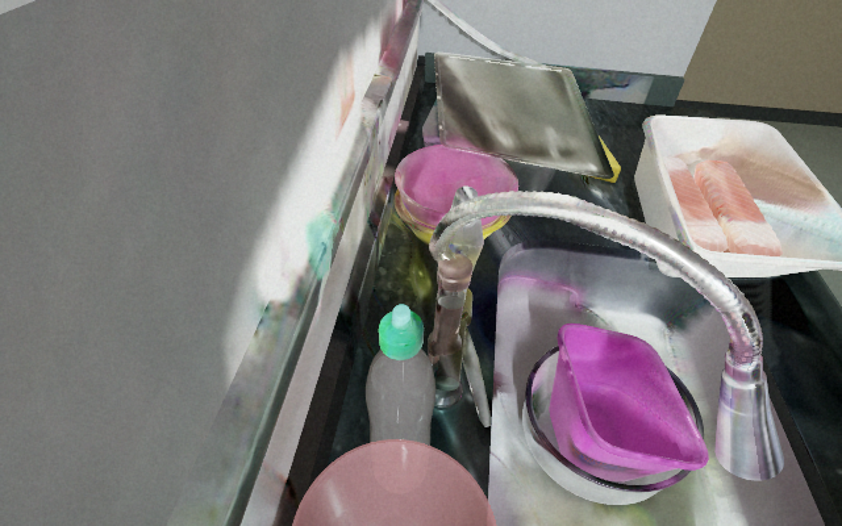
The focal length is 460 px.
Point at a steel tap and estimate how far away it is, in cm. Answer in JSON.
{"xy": [746, 379], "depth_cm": 30.7}
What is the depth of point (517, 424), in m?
0.695
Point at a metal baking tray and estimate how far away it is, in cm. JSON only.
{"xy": [534, 103], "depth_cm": 85.5}
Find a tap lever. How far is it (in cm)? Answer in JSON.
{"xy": [479, 389], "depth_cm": 46.5}
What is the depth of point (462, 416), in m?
0.535
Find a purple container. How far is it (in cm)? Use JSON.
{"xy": [601, 403], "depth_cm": 70.3}
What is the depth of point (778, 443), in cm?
33.4
